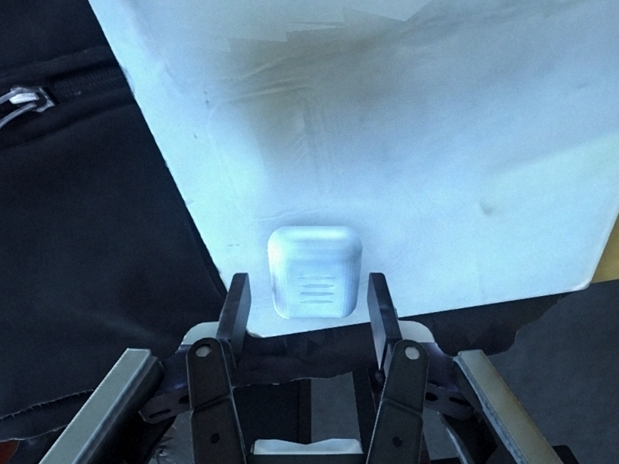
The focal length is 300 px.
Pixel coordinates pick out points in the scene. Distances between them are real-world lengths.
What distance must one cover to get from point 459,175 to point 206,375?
4.96 inches

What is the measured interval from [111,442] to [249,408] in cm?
25.2

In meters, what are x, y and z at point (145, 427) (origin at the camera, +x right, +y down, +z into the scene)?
(-0.057, 0.067, 0.107)

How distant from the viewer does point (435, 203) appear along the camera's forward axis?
137 mm

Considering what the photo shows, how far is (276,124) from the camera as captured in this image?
0.379ft

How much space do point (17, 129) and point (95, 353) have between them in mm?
132

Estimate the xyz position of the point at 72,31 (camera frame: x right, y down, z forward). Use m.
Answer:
(-0.086, -0.073, 0.104)

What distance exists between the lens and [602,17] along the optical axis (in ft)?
0.318

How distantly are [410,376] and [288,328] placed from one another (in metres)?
0.100

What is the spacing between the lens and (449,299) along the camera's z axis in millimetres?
174

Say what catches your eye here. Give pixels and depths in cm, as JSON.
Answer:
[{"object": "small block", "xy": [315, 289], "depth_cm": 13.8}]

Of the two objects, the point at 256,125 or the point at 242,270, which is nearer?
the point at 256,125

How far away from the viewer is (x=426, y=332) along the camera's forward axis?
0.115 meters

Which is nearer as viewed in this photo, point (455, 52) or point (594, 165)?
point (455, 52)

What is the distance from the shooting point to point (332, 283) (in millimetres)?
136

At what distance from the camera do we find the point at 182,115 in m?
0.113

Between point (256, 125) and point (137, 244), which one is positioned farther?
point (137, 244)

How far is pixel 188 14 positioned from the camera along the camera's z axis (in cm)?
9.5
